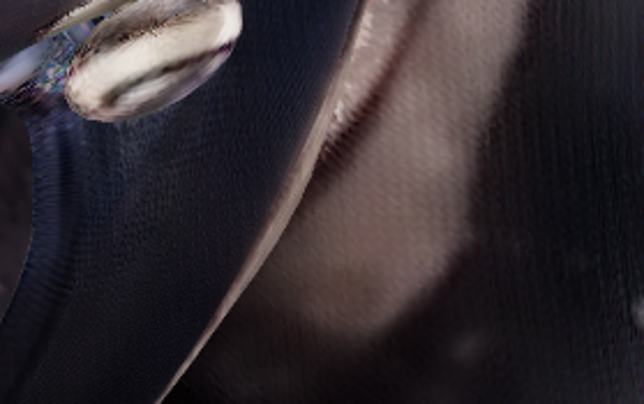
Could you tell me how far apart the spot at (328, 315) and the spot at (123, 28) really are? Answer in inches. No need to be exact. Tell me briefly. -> I get 8 inches.
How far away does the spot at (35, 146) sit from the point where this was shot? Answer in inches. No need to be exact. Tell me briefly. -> Looks like 24 inches.
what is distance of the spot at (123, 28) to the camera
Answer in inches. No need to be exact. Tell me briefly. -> Approximately 22 inches.
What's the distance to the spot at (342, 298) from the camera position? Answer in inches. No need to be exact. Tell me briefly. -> Roughly 29 inches.
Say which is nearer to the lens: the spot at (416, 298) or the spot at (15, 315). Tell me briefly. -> the spot at (15, 315)
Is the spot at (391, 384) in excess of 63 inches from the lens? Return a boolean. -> False
